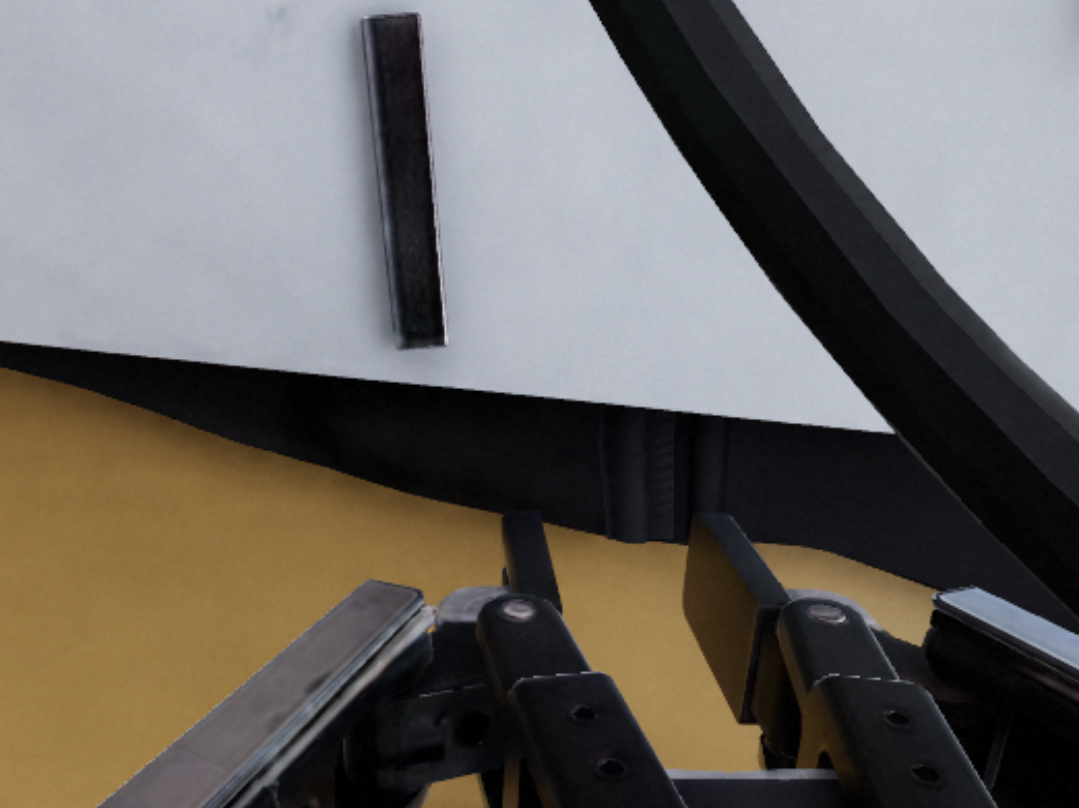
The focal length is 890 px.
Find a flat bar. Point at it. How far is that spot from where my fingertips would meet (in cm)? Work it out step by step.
Where the fingertips would meet: at (612, 556), depth ≈ 17.2 cm
Flat bar: at (387, 100), depth ≈ 15.6 cm
Forward = object depth - fingertip depth = 15.6 - 17.2 = -1.6 cm
Right of the fingertips ≈ -4.2 cm
Down from the fingertips ≈ -8.2 cm
Total distance = sqrt(forward^2 + right^2 + down^2) = sqrt((-1.6)^2 + (-4.2)^2 + (-8.2)^2) = 9.4 cm
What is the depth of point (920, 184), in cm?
16.6
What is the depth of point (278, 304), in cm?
17.1
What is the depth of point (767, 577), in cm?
14.1
